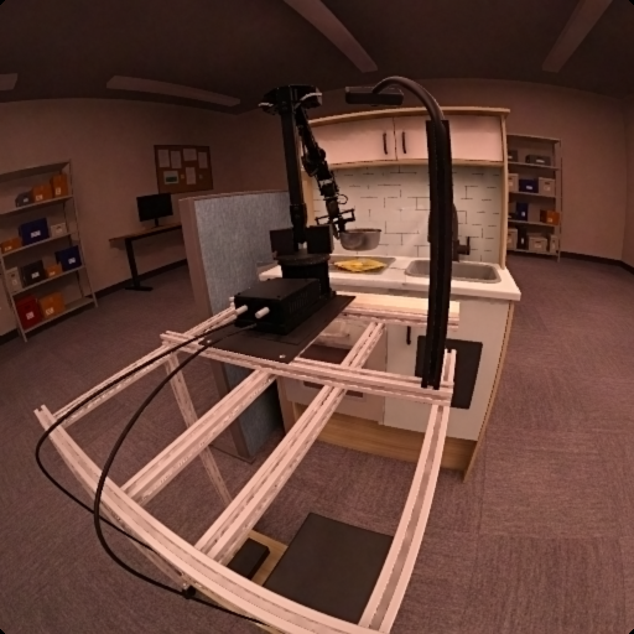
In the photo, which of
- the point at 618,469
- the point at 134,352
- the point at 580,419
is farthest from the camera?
the point at 134,352

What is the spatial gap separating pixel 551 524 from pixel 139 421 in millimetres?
1643

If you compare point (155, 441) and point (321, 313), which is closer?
point (321, 313)

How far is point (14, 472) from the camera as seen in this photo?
76.6cm

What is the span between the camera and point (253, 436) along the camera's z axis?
1.010 metres

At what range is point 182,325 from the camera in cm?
225.8

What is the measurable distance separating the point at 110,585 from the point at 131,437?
0.688 m

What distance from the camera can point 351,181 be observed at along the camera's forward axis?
2.928 ft

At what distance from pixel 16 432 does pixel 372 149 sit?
2.109 metres

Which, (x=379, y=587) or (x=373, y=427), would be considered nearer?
(x=379, y=587)

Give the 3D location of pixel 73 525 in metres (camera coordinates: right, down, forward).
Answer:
(-0.832, 0.713, 0.635)

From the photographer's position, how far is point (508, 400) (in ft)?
3.728

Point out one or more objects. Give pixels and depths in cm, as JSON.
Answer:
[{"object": "round metallic container", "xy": [360, 237], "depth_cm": 72.6}, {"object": "cupboard door", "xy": [378, 133], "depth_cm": 74.1}]

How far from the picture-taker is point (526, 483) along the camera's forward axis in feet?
2.414

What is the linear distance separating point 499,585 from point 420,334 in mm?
712

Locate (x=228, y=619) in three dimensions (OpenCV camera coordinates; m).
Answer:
(-0.215, 0.734, 0.461)

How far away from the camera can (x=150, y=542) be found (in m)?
0.150

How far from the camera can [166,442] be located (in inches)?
42.40
